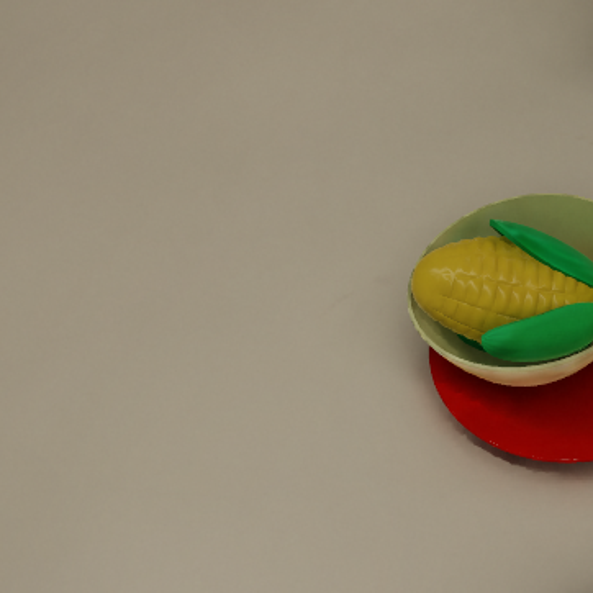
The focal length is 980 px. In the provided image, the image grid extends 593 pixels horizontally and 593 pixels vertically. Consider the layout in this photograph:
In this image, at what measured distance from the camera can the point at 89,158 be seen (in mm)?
504

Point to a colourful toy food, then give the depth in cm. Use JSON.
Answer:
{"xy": [485, 292], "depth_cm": 32.3}

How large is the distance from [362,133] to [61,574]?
235 mm

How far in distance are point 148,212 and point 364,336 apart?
13.8 centimetres

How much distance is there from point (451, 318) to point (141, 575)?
0.477ft

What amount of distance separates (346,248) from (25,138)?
0.209 metres

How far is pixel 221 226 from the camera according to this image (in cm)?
44.7

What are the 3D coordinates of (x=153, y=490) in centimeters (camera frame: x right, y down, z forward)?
(-5.5, 7.4, 37.1)

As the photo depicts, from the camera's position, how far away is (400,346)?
378mm

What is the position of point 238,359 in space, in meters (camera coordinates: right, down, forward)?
(-0.024, 0.026, 0.398)

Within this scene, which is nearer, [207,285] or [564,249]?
[564,249]

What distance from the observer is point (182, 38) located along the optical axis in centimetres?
54.2

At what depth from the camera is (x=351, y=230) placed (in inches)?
16.63

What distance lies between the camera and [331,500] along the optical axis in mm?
346

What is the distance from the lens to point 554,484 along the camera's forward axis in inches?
12.80

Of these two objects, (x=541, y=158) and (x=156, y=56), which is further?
(x=156, y=56)

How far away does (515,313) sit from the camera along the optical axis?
32.3 centimetres

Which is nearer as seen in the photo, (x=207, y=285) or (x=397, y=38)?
(x=207, y=285)
